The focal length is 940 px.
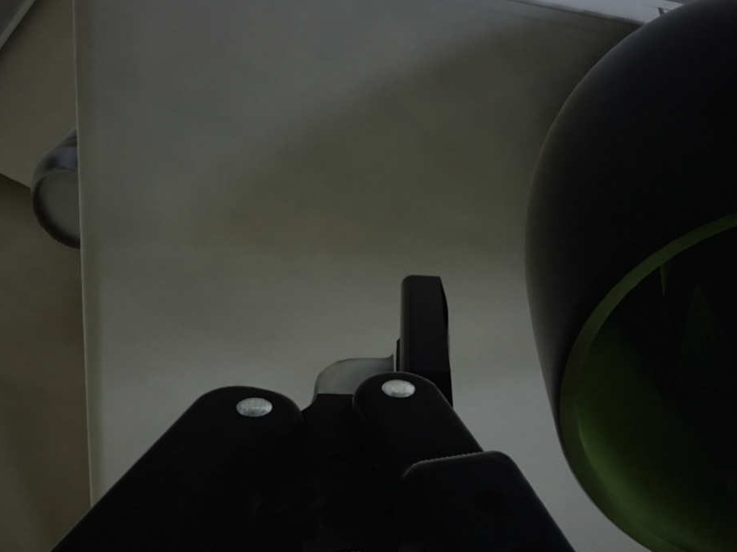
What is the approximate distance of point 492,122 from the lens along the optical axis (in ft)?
0.853

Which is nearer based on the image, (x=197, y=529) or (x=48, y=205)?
(x=197, y=529)

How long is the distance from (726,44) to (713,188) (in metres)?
0.041

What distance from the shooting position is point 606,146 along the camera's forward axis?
17.4 cm

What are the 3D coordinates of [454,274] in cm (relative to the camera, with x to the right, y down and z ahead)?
(2.6, -0.1, 29.0)

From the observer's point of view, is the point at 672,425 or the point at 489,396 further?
the point at 489,396

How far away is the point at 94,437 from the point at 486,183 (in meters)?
0.187

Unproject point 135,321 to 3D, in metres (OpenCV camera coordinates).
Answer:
(-0.080, 0.016, 0.323)

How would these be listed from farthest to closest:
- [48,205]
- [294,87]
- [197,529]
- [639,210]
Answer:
[48,205] > [294,87] > [639,210] > [197,529]

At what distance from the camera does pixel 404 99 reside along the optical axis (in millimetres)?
261

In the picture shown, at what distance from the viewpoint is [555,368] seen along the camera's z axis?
0.166 meters

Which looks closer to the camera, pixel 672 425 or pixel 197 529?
pixel 197 529

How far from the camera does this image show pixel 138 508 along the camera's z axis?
98 mm

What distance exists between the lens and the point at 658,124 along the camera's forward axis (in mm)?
166

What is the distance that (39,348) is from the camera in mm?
600

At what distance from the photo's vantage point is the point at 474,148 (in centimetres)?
26.5

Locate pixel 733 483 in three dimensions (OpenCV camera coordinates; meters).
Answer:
(0.055, 0.031, 0.142)

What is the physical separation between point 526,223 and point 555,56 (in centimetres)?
6.3

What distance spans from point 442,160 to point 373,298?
0.054m

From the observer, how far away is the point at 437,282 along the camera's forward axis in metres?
0.159

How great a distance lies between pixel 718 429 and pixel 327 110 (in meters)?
0.153

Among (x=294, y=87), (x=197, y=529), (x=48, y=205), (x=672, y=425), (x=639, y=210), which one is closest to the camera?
(x=197, y=529)
